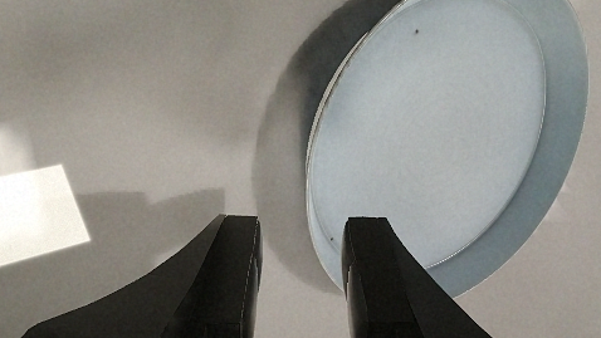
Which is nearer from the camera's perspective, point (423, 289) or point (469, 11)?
point (423, 289)

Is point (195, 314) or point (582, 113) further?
point (582, 113)

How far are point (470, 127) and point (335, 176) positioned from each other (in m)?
0.085

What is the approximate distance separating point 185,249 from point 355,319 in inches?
1.65

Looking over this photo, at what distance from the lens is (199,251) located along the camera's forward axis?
9.0cm

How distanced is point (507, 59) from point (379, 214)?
10.8 cm

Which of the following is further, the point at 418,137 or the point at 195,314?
the point at 418,137

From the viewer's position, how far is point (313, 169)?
17.3 centimetres

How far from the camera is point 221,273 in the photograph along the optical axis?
92 millimetres

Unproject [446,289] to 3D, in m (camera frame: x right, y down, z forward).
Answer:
(0.088, 0.072, 0.226)

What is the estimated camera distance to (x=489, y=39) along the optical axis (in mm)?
186

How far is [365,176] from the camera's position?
18.7 centimetres

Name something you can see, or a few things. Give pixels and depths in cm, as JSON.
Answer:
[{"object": "light blue plate", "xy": [485, 147], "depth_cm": 21.5}]

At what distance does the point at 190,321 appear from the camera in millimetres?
79

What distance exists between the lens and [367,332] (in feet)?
0.268

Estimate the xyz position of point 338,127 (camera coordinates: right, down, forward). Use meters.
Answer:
(0.018, -0.019, 0.170)

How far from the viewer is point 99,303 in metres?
0.067

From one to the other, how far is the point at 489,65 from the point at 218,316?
0.183 meters
